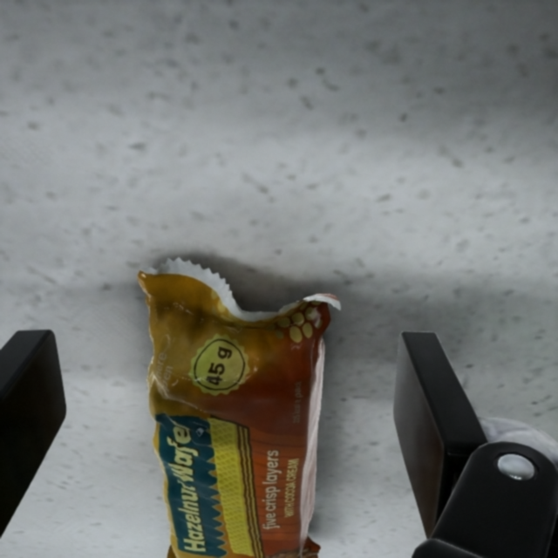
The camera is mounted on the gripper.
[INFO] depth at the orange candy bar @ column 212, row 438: 15 centimetres.
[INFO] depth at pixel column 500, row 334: 16 centimetres.
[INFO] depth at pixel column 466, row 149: 13 centimetres.
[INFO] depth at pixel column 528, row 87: 12 centimetres.
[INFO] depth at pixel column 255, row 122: 12 centimetres.
